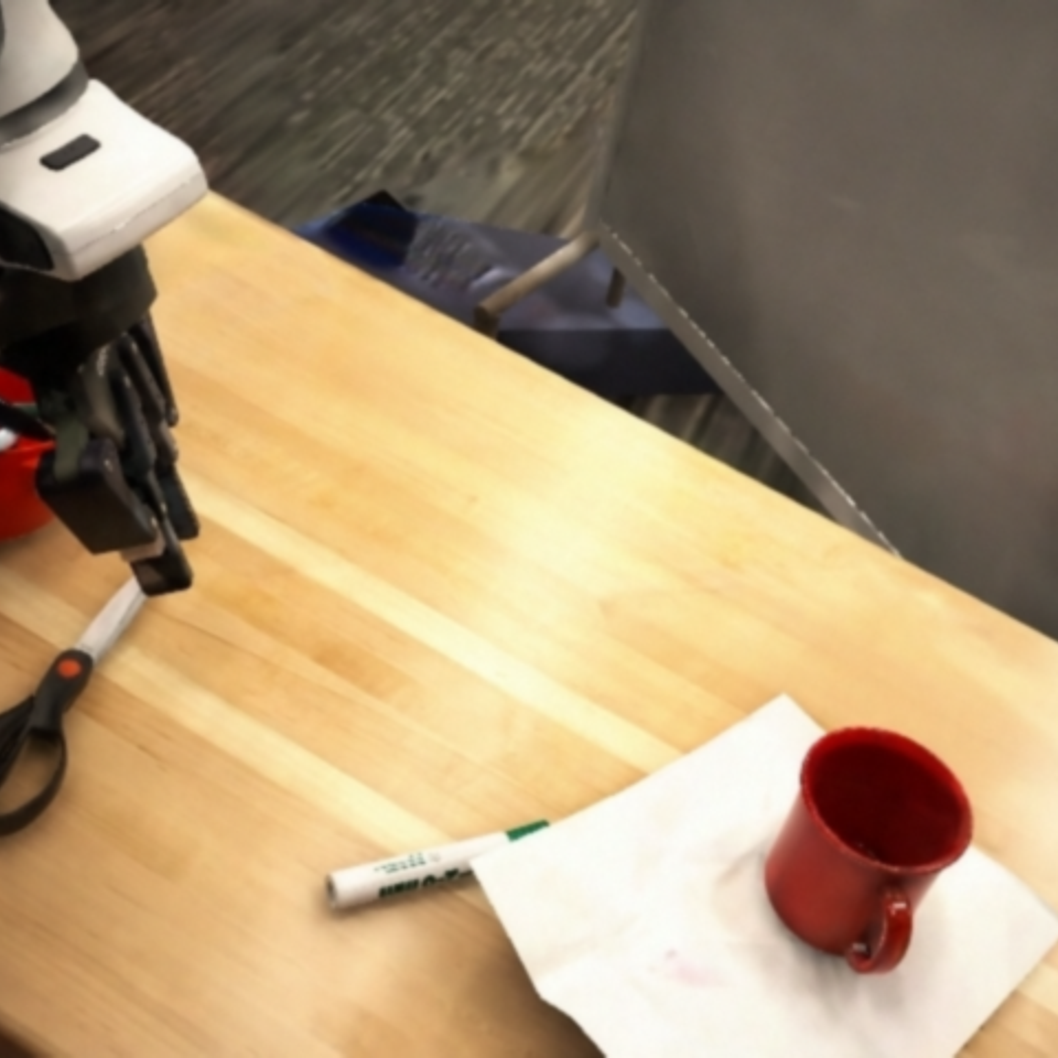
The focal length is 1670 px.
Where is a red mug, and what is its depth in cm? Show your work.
Location: (891, 810)
Endpoints: (804, 942), (919, 745)
Size in pixels = sqrt((919 - 804)**2 + (942 - 745)**2) = 228 px
True size ~ 11.5 cm
Depth = focal length * true size / size in pixels = 1670 * 11.5 / 228 = 84.2 cm
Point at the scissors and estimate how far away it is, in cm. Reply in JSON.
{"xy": [67, 677], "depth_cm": 83.5}
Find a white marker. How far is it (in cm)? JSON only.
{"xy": [351, 887], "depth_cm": 78.3}
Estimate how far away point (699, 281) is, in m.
2.566
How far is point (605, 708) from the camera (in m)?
0.933
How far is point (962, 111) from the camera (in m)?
2.044
